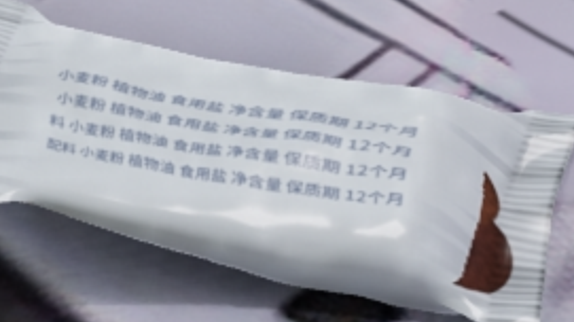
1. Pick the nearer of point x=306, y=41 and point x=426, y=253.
Point x=426, y=253.
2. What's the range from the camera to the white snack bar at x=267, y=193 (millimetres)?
350mm.
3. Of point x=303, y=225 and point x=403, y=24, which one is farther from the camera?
Point x=403, y=24.
